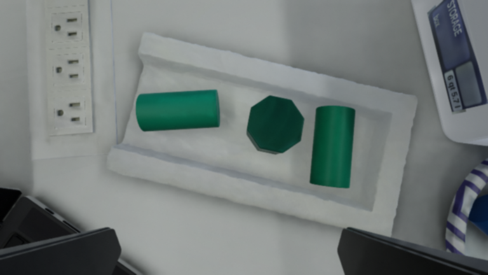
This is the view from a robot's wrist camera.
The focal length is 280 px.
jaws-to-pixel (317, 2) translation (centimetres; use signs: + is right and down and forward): 7.1, -5.0, 21.5
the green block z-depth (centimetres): 18.9
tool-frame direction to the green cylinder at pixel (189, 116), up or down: down
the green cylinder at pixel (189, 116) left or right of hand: left
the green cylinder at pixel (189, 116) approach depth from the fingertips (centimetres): 12.0
